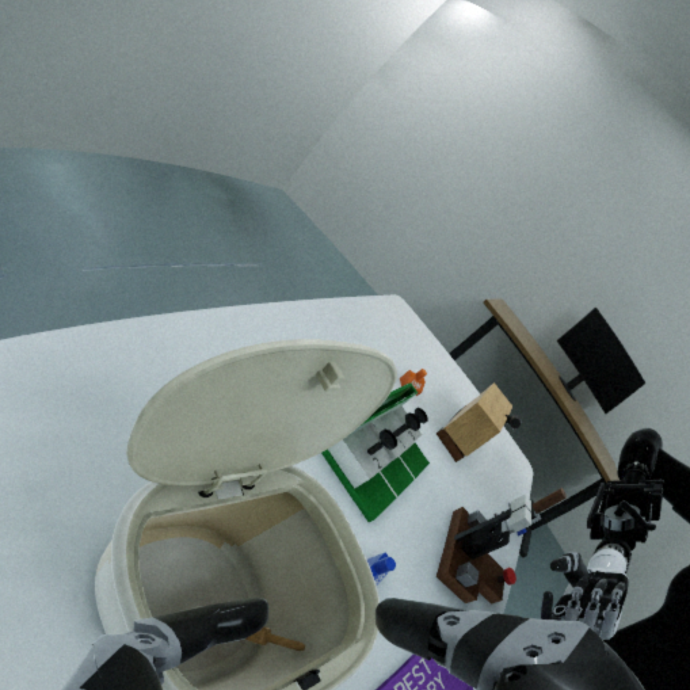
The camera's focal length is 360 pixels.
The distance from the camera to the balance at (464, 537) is 40.9 centimeters.
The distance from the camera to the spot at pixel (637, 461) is 49.5 centimeters.
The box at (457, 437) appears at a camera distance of 57.6 centimeters.
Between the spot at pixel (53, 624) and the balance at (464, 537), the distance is 44.8 centimeters.
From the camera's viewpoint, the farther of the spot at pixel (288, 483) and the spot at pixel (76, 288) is the spot at pixel (76, 288).
